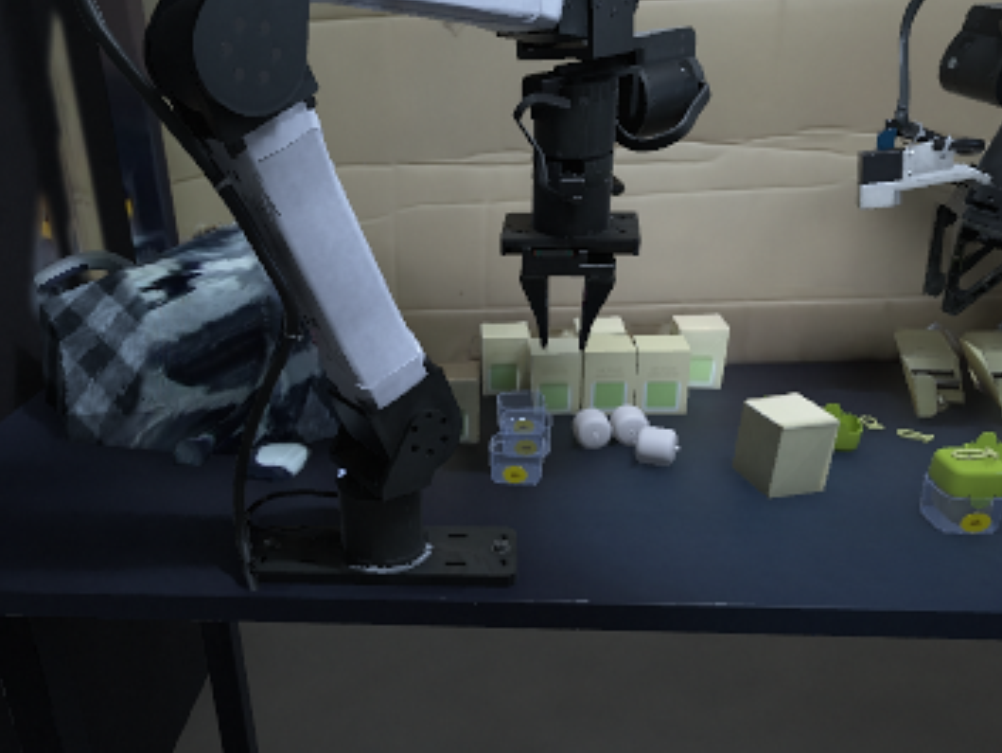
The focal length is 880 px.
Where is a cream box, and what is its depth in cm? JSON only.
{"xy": [776, 436], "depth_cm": 70.1}
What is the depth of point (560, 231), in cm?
63.8
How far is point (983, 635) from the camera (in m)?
0.581
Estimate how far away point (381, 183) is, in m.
0.993
